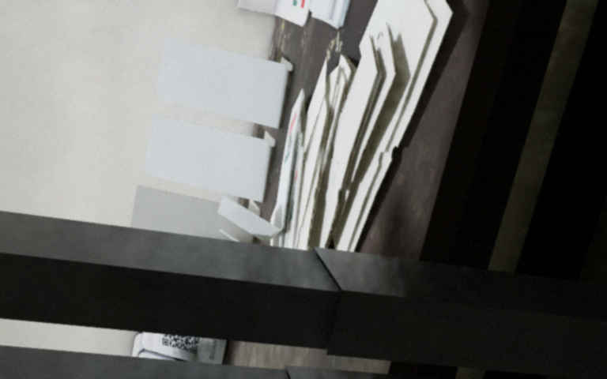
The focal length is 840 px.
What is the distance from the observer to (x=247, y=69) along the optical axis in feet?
4.28

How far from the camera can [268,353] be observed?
1.21 m

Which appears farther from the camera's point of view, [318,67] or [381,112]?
[318,67]

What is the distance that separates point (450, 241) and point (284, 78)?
0.59m

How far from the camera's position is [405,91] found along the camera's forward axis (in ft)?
2.69

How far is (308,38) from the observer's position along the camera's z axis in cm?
124.8

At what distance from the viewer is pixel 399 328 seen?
21.47 inches

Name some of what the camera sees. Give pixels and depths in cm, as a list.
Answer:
- white qr stand [203, 150]: 134.8 cm

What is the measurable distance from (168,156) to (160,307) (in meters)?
0.87

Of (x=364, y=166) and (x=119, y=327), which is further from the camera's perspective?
(x=364, y=166)

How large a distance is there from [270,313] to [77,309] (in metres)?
0.12

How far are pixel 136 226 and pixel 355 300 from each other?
0.90m

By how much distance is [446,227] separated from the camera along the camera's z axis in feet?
2.53

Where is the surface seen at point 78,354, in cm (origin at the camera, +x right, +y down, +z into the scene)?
(-15.3, 11.2, 57.4)

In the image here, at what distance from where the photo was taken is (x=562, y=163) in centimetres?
166.3

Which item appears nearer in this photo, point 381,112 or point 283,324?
point 283,324

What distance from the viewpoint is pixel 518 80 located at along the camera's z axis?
0.79 metres

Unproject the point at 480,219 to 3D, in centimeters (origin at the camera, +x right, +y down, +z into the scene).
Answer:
(17.2, 3.0, 82.3)
